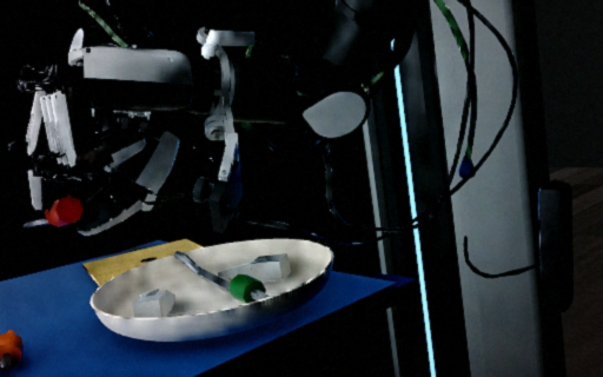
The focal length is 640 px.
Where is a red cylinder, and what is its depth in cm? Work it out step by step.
Location: (70, 207)
Edges: (59, 199), (68, 223)
Size in the image = sqrt((68 - 59)**2 + (223 - 199)**2) = 26 px
Real size ~ 2.0 cm
Depth = focal length * real size / size in the image = 640 * 2.0 / 26 = 49.2 cm
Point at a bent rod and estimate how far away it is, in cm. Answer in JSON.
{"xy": [240, 284], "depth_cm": 47.6}
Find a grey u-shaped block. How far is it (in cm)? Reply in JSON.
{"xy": [257, 270], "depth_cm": 55.4}
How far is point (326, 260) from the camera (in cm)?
53.5
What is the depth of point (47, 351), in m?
0.48
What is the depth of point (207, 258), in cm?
61.3
